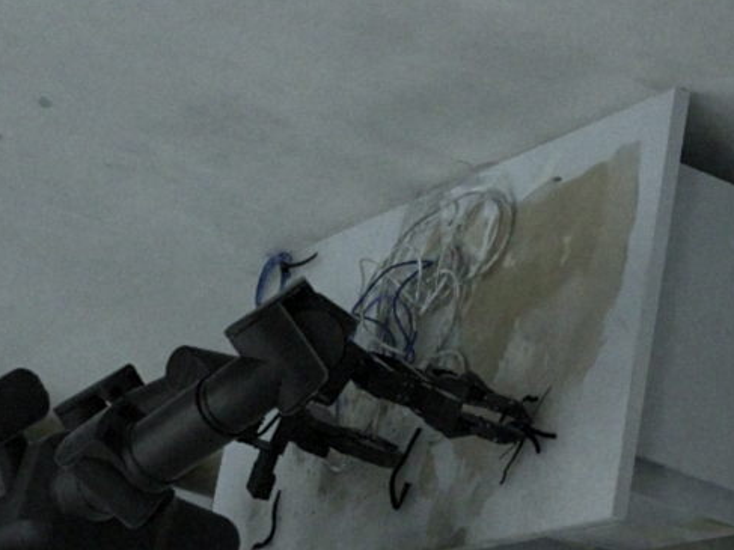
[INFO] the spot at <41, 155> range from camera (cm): 397
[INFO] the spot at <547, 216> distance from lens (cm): 346
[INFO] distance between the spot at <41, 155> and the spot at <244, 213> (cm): 36
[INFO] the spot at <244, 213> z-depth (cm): 405
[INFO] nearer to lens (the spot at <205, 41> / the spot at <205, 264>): spot at <205, 41>
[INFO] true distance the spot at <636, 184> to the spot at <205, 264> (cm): 136
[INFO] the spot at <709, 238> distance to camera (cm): 331
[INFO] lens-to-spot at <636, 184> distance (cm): 328
